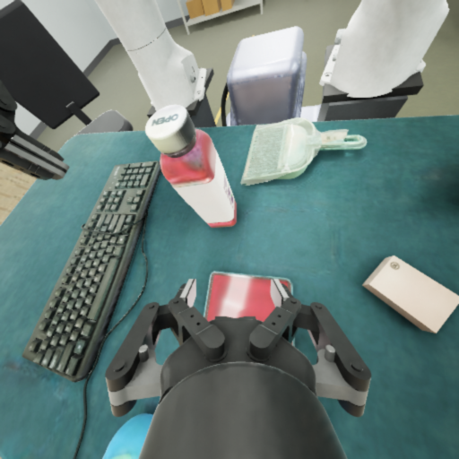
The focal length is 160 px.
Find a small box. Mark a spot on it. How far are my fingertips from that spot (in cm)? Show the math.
Where the fingertips would meet: at (233, 284), depth ≈ 18.8 cm
Small box: at (406, 281), depth ≈ 19.8 cm
Forward = object depth - fingertip depth = 19.8 - 18.8 = 1.0 cm
Right of the fingertips ≈ 21.5 cm
Down from the fingertips ≈ 0.0 cm
Straight-line distance = √(forward² + right² + down²) = √(1.0² + 21.5² + 0.0²) = 21.5 cm
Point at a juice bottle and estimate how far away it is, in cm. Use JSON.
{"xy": [198, 182], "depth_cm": 18.0}
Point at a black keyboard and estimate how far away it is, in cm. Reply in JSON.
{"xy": [101, 281], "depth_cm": 30.2}
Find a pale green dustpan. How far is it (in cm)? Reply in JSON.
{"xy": [283, 151], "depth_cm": 30.0}
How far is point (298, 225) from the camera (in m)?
0.274
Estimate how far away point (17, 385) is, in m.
0.285
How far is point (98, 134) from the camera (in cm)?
55.7
